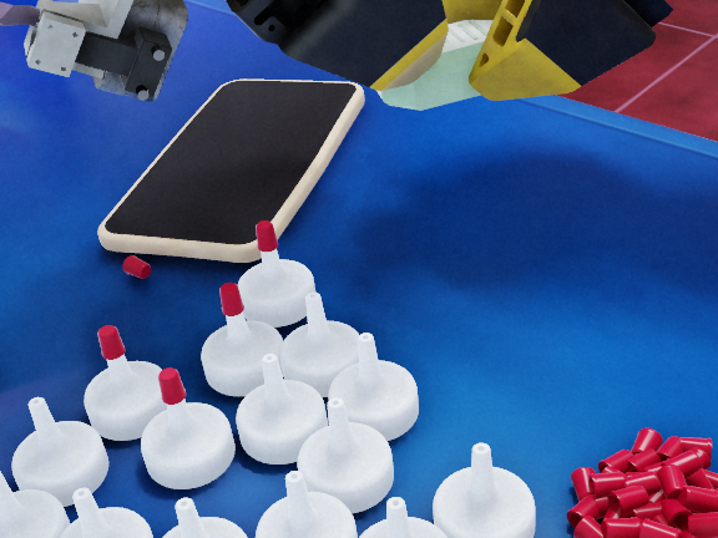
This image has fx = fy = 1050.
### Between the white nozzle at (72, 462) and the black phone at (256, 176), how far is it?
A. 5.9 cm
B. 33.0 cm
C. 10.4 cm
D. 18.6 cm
D

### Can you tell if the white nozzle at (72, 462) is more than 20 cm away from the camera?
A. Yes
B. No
A

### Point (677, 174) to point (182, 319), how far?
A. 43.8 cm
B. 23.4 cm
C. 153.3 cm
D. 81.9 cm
B

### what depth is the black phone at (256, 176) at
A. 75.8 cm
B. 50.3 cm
B

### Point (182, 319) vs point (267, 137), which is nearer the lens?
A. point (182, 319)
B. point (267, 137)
A

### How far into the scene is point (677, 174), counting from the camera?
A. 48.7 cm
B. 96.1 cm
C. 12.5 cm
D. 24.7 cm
A

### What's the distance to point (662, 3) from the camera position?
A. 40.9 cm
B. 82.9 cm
A

